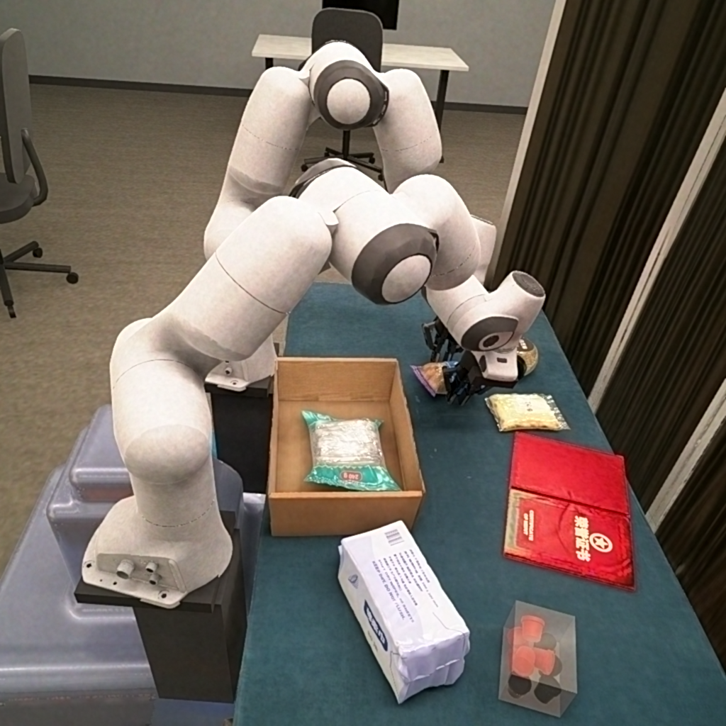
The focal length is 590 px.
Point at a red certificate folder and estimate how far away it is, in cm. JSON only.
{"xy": [553, 486], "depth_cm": 113.4}
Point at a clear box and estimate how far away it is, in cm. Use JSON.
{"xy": [537, 676], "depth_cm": 77.3}
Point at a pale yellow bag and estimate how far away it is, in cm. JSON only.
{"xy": [507, 408], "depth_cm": 127.2}
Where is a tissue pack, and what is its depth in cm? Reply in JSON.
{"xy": [400, 585], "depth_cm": 83.6}
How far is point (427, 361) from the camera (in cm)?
143.4
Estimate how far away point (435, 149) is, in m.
1.05
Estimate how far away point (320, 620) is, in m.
0.89
